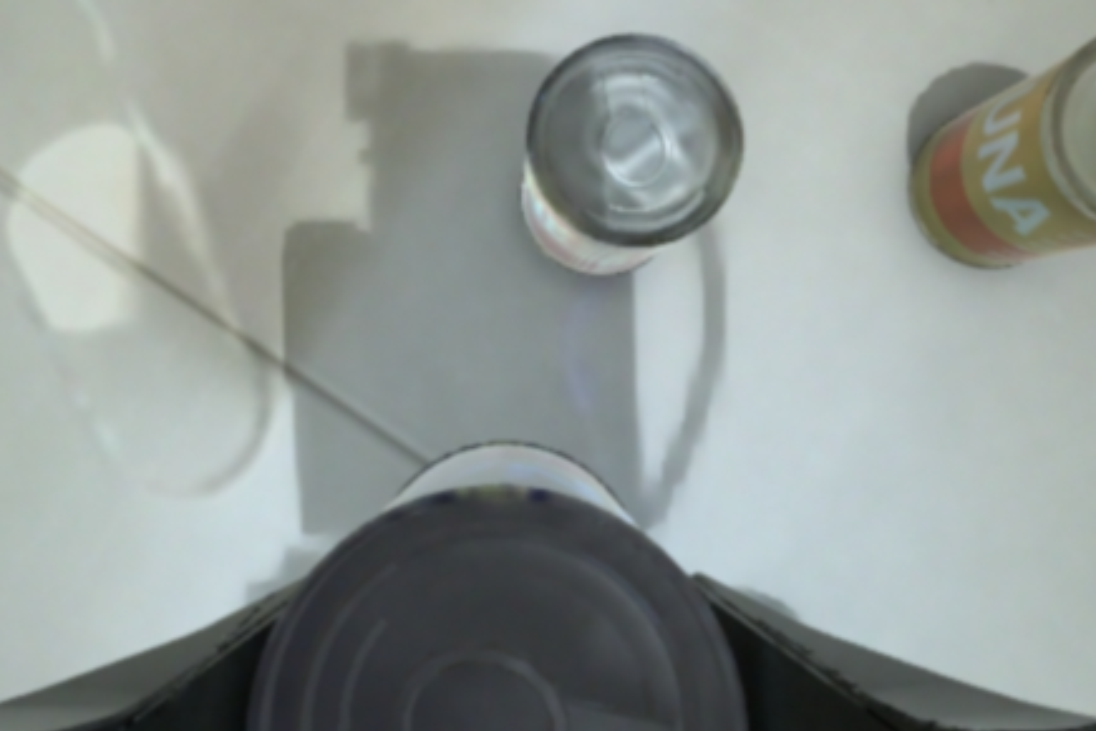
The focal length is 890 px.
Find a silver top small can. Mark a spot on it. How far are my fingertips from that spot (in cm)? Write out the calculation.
Where the fingertips would meet: pixel (502, 565), depth ≈ 13.2 cm
Silver top small can: pixel (621, 175), depth ≈ 22.1 cm
Forward = object depth - fingertip depth = 22.1 - 13.2 = 8.9 cm
Right of the fingertips ≈ 2.9 cm
Down from the fingertips ≈ -7.0 cm
Distance = √(forward² + right² + down²) = √(8.9² + 2.9² + (-7.0)²) = 11.7 cm
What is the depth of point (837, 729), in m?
0.08
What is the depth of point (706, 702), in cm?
9.8
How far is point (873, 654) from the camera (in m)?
0.09
